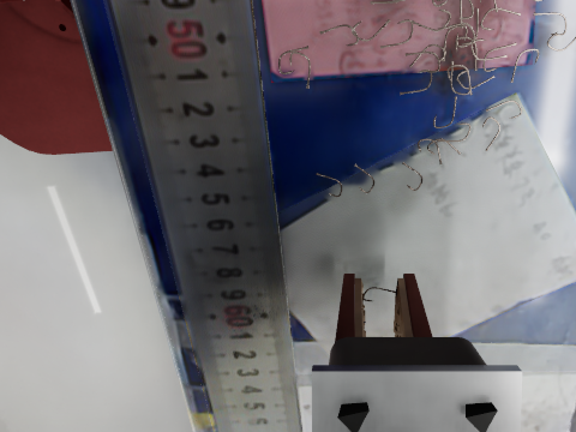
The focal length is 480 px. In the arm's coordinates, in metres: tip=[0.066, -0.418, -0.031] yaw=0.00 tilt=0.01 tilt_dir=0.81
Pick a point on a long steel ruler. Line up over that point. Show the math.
Long steel ruler: at (179, 52)
Spot straight below the gripper: (375, 270)
Error right in the image: about -0.057 m
Error up in the image: about 0.077 m
Image right, in the arm's axes = (cos(yaw), sin(yaw)) = (cos(0.00), sin(0.00)) = (1.000, 0.000)
Image up, in the arm's axes = (-sin(yaw), cos(yaw)) = (0.000, 1.000)
Move = error right * image right + error up * image up = -0.057 * (1.000, 0.000) + 0.077 * (0.000, 1.000) = (-0.057, 0.077) m
Goal = tip + move = (0.066, -0.418) + (-0.057, 0.077) = (0.009, -0.341) m
Distance to move = sqrt((-0.057)^2 + 0.077^2) = 0.096 m
Lined up to begin with (within 0.02 m)? 0.096 >= 0.02, so no
